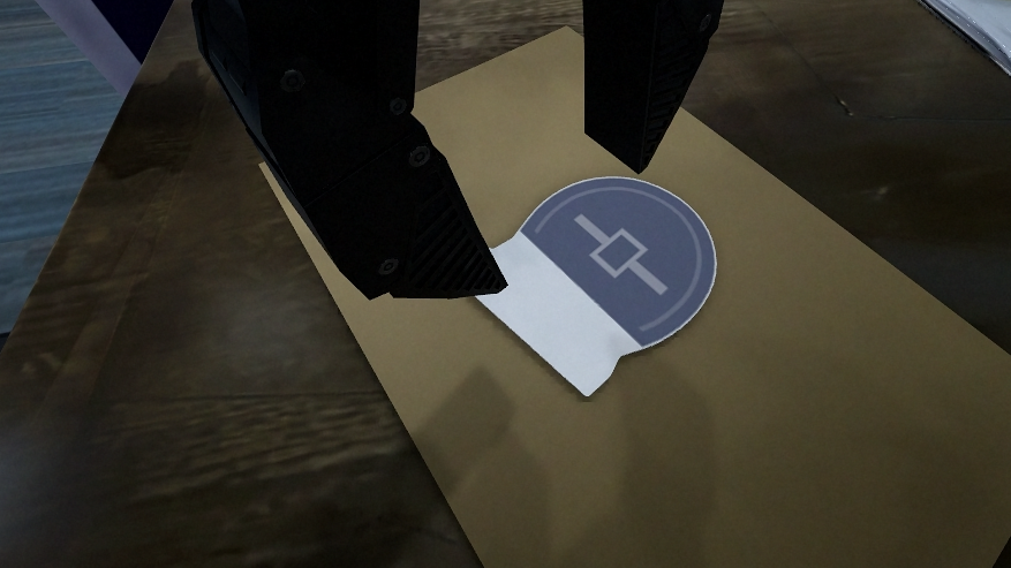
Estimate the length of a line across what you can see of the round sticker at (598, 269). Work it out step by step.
Physical size ≈ 10.0 cm
Edges: (541, 203), (660, 341)
Size in pixels = √((660 - 541)² + (341 - 203)²) = 182 px
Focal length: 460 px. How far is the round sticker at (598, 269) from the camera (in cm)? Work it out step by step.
Depth = focal length · physical size / size in pixels = 460 · 10.0 / 182 = 25.3 cm
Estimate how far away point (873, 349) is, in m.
0.227
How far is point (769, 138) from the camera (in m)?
0.315
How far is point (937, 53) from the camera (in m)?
0.374
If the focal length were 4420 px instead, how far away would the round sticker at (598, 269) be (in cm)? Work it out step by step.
Depth = focal length · physical size / size in pixels = 4420 · 10.0 / 182 = 242.9 cm
